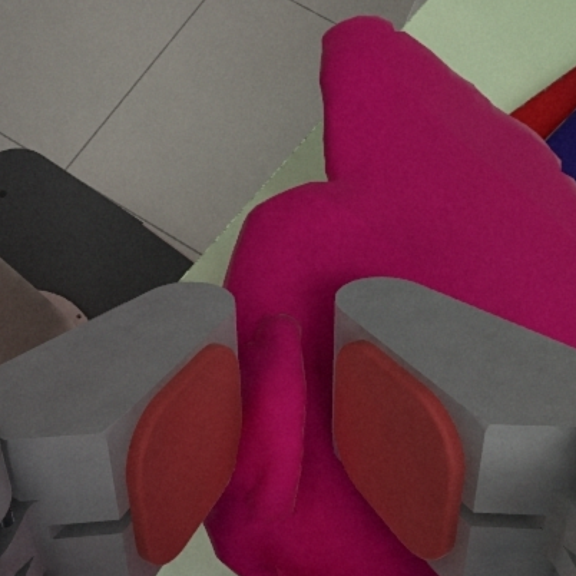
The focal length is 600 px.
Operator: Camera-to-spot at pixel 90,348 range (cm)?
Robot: Approximately 9.8 cm.
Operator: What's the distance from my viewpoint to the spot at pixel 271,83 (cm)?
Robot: 121.0 cm.
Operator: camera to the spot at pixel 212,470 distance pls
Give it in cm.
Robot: Depth: 10.7 cm.
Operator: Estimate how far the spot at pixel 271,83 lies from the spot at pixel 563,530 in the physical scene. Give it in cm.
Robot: The distance is about 121.5 cm.
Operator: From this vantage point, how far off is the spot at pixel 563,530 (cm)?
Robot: 8.7 cm.
